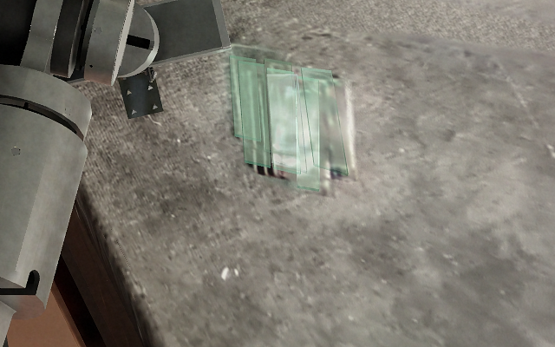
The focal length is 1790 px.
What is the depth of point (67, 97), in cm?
106.7
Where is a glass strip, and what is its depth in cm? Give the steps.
Position in the image: (293, 150)
Edge pixels: (269, 125), (302, 122)
Apparent size = √((302 - 269)² + (125 - 122)²) = 33 px
Physical size ≈ 3.0 cm
Distance = focal length × physical size / apparent size = 1790 × 3.0 / 33 = 162.7 cm
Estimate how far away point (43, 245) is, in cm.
103.5
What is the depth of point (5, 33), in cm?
108.8
